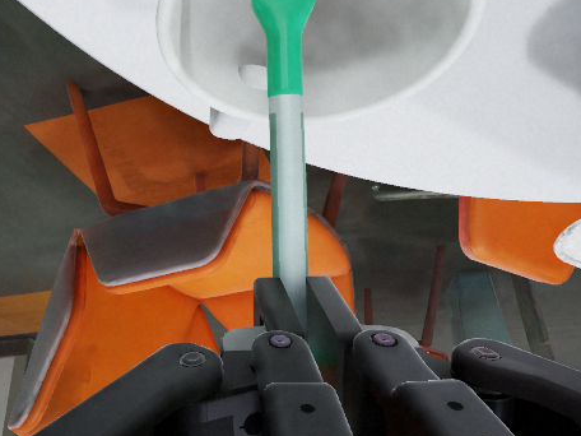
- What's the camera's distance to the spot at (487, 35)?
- approx. 12.4 inches
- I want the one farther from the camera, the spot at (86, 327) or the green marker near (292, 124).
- the spot at (86, 327)
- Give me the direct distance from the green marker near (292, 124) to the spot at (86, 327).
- approx. 47.5 inches
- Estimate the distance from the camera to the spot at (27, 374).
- approx. 45.2 inches
